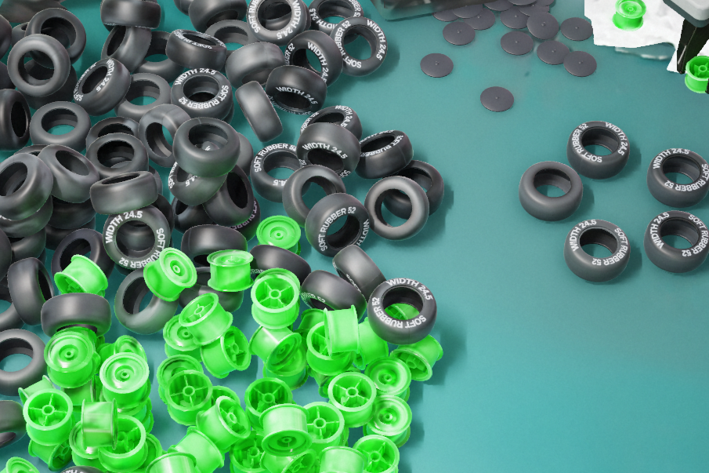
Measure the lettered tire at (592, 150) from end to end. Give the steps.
Physical span: about 5.0 cm
Edge pixels: (566, 150), (629, 150)
Apparent span = 629 - 566 = 63 px
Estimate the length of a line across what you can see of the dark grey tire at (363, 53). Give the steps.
Physical span: about 5.0 cm
Edge pixels: (351, 17), (370, 73)
Apparent span = sqrt((370 - 351)^2 + (73 - 17)^2) = 59 px
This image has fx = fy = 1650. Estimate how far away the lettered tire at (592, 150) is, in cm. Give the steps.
Depth = focal length * physical span / apparent span = 1650 * 5.0 / 63 = 131.0 cm
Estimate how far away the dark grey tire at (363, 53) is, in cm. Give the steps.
Depth = focal length * physical span / apparent span = 1650 * 5.0 / 59 = 139.8 cm
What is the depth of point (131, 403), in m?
1.136
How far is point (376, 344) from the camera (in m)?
1.190
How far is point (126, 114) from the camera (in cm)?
134.0
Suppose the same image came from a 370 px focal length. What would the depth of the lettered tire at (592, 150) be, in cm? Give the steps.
Depth = focal length * physical span / apparent span = 370 * 5.0 / 63 = 29.4 cm
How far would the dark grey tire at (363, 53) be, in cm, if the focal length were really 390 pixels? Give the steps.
Depth = focal length * physical span / apparent span = 390 * 5.0 / 59 = 33.1 cm
